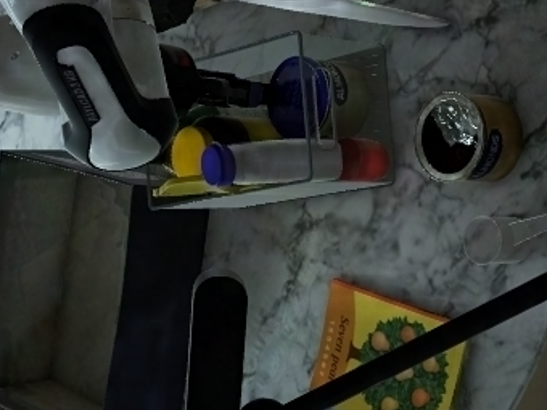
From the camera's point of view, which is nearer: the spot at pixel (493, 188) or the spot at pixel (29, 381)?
The spot at pixel (493, 188)
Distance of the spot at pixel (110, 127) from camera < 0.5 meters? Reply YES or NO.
NO
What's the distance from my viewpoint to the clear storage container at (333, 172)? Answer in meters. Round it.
About 1.5 meters
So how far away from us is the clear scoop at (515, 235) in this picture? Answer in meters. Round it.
About 1.4 meters
